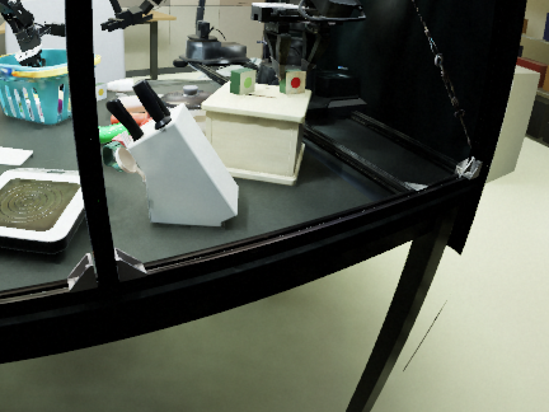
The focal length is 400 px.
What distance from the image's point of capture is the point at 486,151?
2.073 ft

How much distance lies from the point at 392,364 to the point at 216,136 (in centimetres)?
68.6

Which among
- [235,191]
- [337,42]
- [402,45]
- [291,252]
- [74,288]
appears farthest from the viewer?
[337,42]

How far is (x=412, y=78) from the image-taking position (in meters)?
0.720

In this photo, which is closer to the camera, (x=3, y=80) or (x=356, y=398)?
(x=3, y=80)

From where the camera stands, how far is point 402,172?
0.674 metres

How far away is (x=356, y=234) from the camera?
507 millimetres

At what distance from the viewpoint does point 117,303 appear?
36.6cm

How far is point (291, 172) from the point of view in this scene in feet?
1.947

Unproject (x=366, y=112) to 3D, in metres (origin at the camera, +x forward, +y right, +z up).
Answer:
(0.901, 0.216, 0.214)

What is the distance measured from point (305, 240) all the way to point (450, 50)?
444 mm

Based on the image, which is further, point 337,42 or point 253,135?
point 337,42

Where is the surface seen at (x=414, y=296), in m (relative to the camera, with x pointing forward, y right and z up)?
(0.754, 0.276, -0.185)

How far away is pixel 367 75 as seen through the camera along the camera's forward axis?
2.853 ft

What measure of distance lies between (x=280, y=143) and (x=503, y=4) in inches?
16.13

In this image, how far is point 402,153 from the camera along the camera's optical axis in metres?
0.747

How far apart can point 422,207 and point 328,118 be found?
0.382 meters
